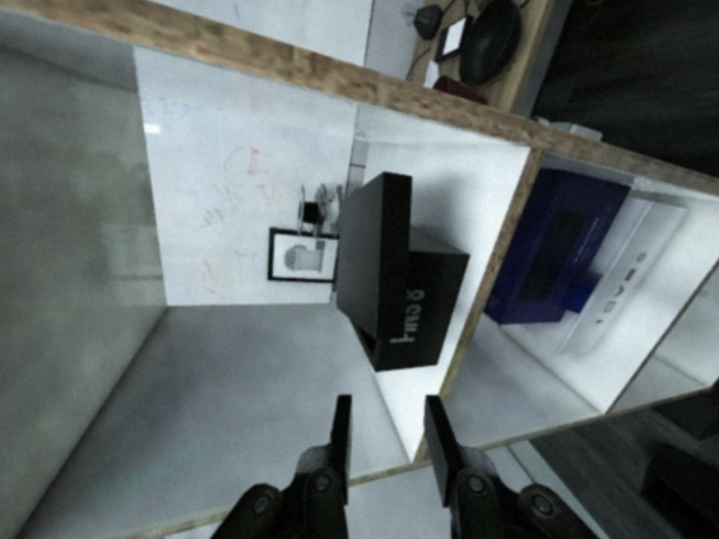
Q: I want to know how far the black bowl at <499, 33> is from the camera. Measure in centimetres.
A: About 63.4 cm.
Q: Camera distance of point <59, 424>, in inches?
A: About 8.5 in.
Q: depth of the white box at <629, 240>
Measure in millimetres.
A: About 277 mm.
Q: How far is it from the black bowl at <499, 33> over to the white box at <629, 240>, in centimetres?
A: About 65.8 cm.
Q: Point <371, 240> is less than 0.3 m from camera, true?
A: Yes.
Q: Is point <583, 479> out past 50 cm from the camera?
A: Yes.
